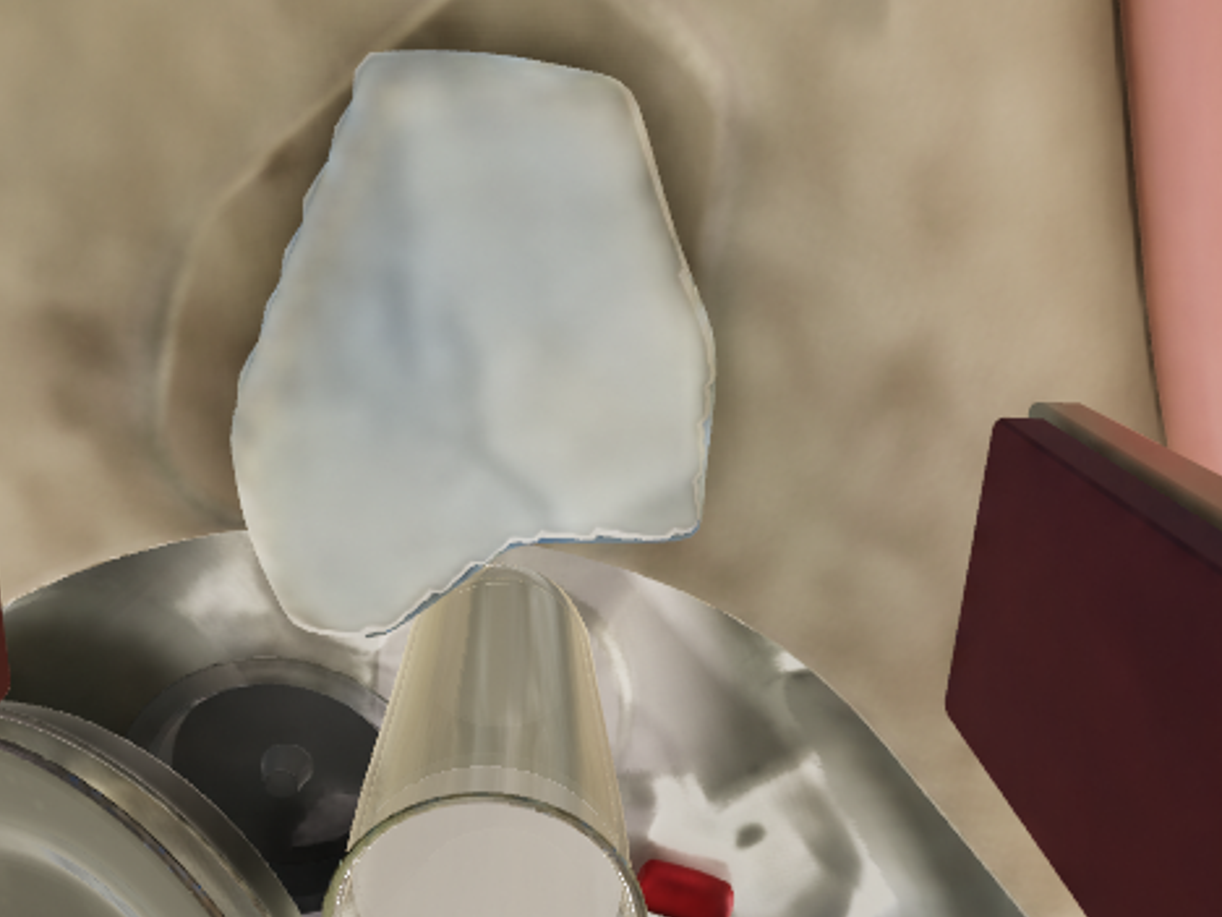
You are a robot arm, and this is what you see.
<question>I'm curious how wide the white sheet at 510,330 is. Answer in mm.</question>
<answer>About 51 mm.</answer>
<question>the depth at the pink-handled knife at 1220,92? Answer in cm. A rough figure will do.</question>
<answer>About 10 cm from the camera.</answer>
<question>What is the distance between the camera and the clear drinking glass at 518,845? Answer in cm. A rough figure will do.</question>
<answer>It's about 23 cm away.</answer>
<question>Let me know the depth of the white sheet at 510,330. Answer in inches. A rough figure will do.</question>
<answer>It's roughly 4 in from the lens.</answer>
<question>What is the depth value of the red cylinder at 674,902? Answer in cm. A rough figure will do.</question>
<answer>The red cylinder at 674,902 sits about 35 cm away.</answer>
